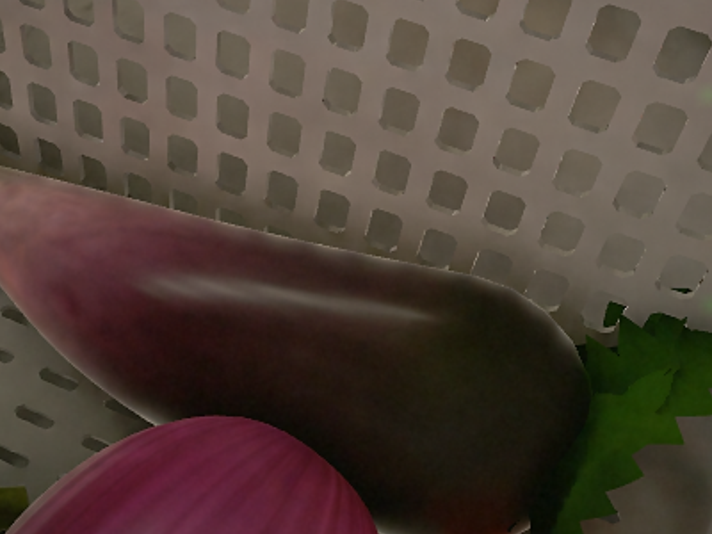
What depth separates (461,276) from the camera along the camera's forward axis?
0.758ft

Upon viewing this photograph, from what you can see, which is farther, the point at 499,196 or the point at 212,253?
the point at 499,196

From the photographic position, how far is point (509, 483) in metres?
0.218

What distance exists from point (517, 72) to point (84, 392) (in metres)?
0.121

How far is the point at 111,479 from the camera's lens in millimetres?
196

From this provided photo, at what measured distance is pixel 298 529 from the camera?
0.196 metres

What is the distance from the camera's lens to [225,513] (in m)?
0.191

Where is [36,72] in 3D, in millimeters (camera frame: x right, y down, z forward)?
(-61, -37, 260)

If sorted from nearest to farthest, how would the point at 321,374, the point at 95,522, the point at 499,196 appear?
the point at 95,522 → the point at 321,374 → the point at 499,196

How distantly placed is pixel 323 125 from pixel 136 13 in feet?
0.342

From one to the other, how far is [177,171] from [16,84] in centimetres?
3.6

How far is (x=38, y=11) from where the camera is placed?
249mm

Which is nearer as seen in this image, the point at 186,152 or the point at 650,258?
the point at 650,258

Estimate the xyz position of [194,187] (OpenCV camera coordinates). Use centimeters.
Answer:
(-3.1, -1.5, 26.2)

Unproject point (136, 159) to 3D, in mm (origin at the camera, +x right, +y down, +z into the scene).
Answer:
(-43, -21, 264)

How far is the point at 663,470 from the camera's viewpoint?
0.253 metres

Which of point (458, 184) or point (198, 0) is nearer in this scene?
point (198, 0)

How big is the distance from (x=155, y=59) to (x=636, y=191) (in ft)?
0.358

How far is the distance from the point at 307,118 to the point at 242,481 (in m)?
0.070

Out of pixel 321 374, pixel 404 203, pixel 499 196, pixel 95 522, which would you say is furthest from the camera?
pixel 499 196

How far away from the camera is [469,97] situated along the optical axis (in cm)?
22.0

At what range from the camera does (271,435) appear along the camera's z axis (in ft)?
0.690

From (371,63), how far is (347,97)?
8.5cm
